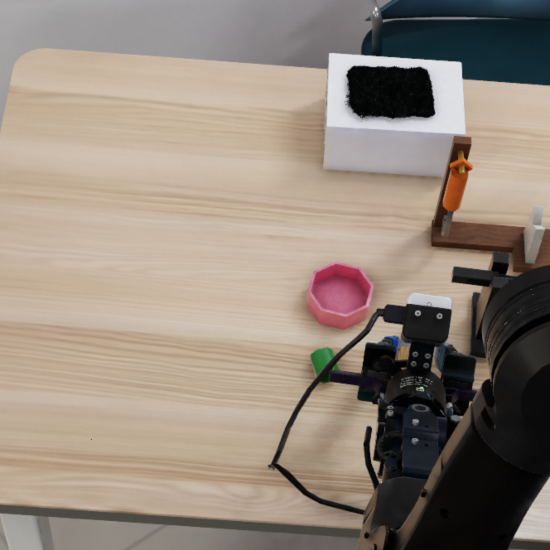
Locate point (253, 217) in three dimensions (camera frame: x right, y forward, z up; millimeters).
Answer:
(-24, 1521, 64)

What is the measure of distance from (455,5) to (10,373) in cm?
109.6

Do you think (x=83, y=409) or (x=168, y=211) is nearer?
(x=83, y=409)

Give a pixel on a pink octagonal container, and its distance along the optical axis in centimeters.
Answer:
(330, 299), 145.8 centimeters

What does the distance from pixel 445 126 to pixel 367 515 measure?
0.58 m

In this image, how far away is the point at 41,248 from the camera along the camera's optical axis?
148.0 cm

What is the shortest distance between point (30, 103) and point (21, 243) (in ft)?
0.67

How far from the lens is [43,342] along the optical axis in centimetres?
141.2

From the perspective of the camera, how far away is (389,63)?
1556 mm

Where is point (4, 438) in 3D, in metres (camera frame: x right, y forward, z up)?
(-0.267, 1.346, -0.162)

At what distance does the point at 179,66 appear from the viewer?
5.399ft

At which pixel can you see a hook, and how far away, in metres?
[457,180], 1.400 metres

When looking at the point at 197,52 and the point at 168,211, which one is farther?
the point at 197,52

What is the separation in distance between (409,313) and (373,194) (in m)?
0.33

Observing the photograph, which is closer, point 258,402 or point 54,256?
point 258,402

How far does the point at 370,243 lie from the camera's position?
1509 millimetres

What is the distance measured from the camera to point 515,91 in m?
1.65

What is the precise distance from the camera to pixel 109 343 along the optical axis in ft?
4.65

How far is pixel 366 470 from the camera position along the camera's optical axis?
1347mm
